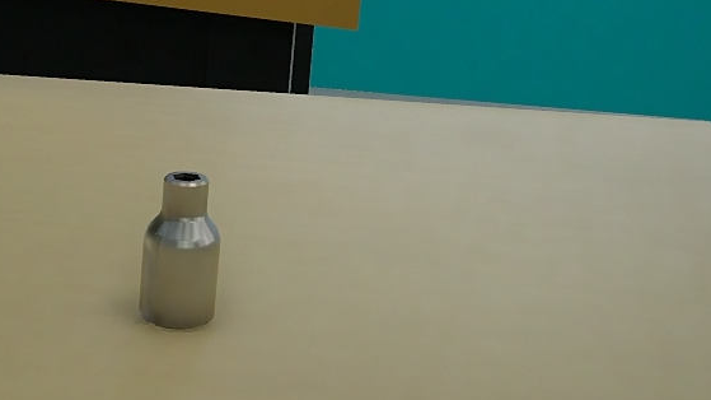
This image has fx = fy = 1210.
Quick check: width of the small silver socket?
Probably around 12 mm.
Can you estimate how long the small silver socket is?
My estimate is 24 mm.
